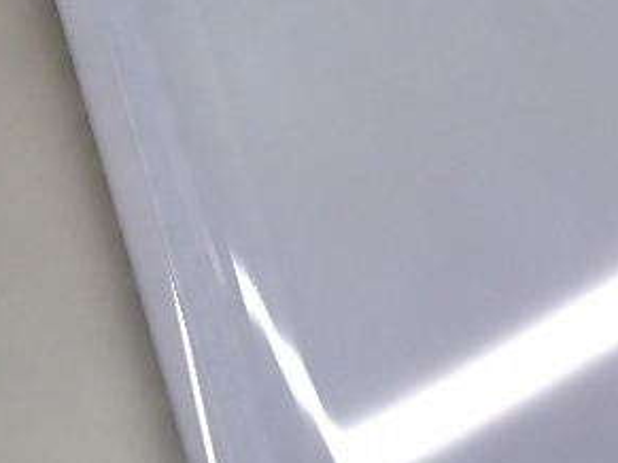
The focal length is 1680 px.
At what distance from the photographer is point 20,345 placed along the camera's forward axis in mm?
298

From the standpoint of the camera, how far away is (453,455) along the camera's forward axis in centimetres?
28.1

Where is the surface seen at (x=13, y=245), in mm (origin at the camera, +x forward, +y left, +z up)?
(302, 52, -2)

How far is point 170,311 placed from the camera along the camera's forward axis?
11.01 inches

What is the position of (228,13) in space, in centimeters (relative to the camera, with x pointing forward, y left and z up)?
(30.1, 1.4, 3.9)

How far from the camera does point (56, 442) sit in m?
0.294

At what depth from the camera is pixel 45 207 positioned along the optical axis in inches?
11.89

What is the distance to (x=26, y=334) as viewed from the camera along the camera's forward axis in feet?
0.978

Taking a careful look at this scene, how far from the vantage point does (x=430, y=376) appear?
0.932 ft

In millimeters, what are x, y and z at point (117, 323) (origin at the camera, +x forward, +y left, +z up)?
(296, 33, -16)

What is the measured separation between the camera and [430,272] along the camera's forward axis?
28.8cm

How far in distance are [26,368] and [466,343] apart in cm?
7.7

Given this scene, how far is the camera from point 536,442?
0.280 m
